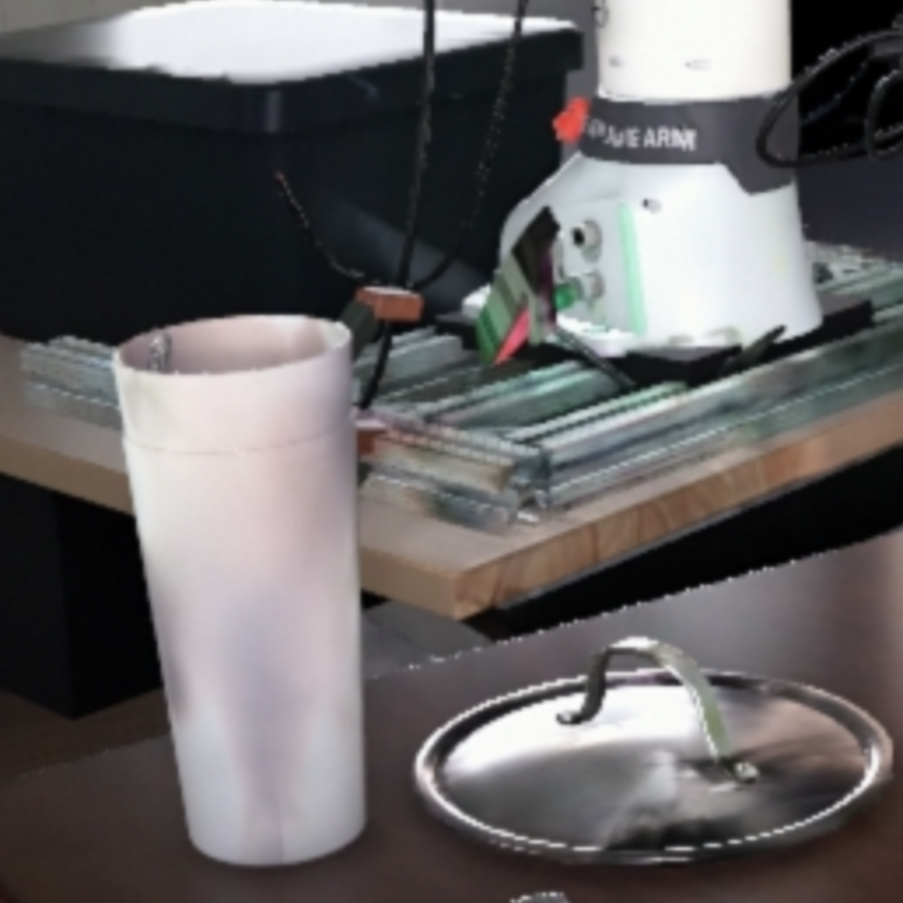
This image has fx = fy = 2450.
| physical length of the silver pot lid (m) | 0.194 |
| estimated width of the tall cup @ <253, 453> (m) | 0.079 |
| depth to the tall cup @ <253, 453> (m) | 0.883 |
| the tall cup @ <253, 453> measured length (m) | 0.211 |
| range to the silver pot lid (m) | 0.957 |
